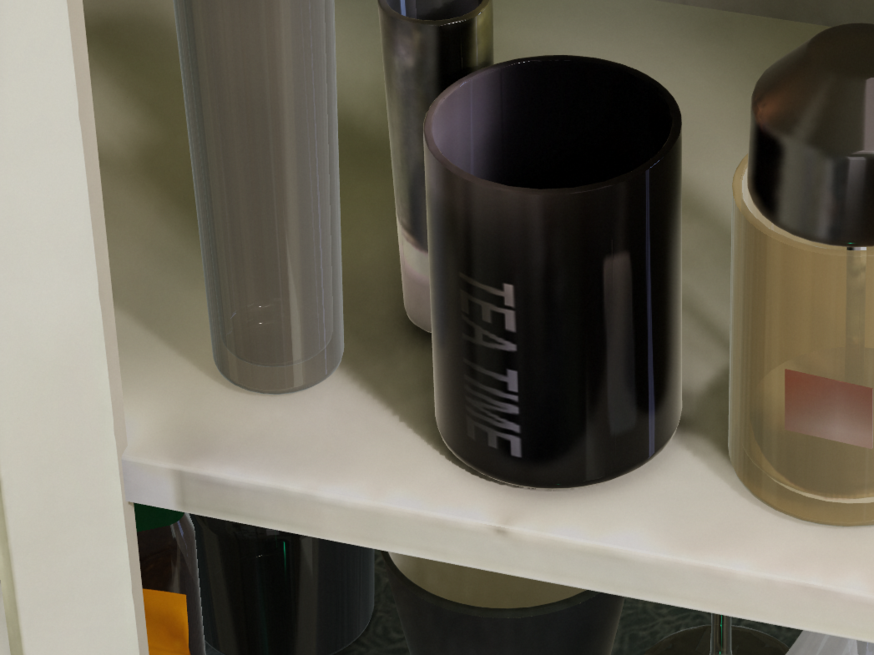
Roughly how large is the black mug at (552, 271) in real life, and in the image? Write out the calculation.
True span ≈ 13.2 cm
Edge pixels: (552, 55), (552, 488)
Apparent span = 488 - 55 = 433 px
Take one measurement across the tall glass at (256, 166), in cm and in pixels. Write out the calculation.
True span ≈ 4.5 cm
Edge pixels: (191, 168), (338, 164)
Apparent span = √((338 - 191)² + (168 - 164)²) = 147 px
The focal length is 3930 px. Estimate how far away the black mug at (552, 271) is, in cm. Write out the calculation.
Distance from the camera = focal length × true span / apparent span = 3930 × 13.2 / 433 = 119.8 cm
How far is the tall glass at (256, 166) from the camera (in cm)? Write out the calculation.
Distance from the camera = focal length × true span / apparent span = 3930 × 4.5 / 147 = 120.3 cm
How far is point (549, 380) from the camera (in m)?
1.176
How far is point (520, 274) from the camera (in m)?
1.155
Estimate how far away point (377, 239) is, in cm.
131.9
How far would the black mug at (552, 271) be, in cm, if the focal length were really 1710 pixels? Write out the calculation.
Distance from the camera = focal length × true span / apparent span = 1710 × 13.2 / 433 = 52.1 cm
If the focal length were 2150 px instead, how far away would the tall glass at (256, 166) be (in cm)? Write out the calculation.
Distance from the camera = focal length × true span / apparent span = 2150 × 4.5 / 147 = 65.8 cm
